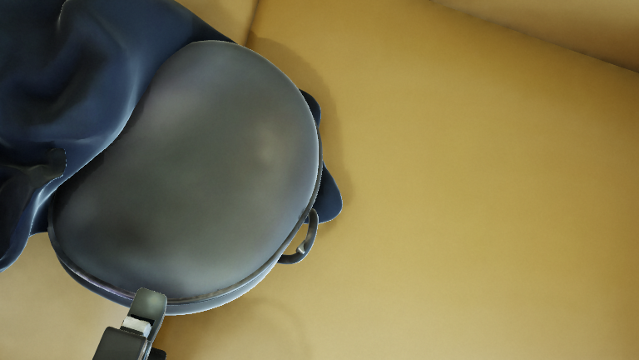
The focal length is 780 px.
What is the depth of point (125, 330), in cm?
50.9
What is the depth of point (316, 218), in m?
0.62
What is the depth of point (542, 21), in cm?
79.2
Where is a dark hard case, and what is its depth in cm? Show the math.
Pixel: (206, 217)
Edges: (113, 302), (296, 86)
Apparent size = √((296 − 113)² + (302 − 86)²) = 283 px
Real size ≈ 22.9 cm
Distance from the camera = focal length × real size / apparent size = 780 × 22.9 / 283 = 63.1 cm
